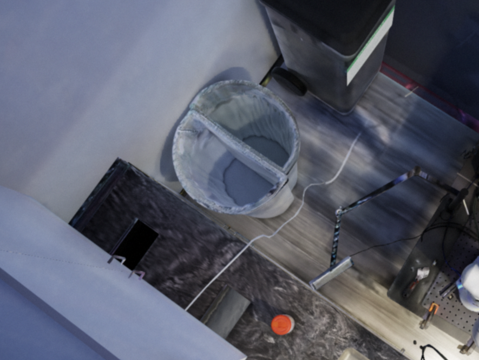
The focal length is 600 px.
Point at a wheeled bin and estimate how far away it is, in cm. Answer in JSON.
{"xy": [353, 7], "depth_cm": 234.6}
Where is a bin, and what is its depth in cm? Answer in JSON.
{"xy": [235, 99], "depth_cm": 282.8}
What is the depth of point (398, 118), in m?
3.329
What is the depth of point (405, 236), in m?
3.229
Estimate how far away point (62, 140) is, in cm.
201.3
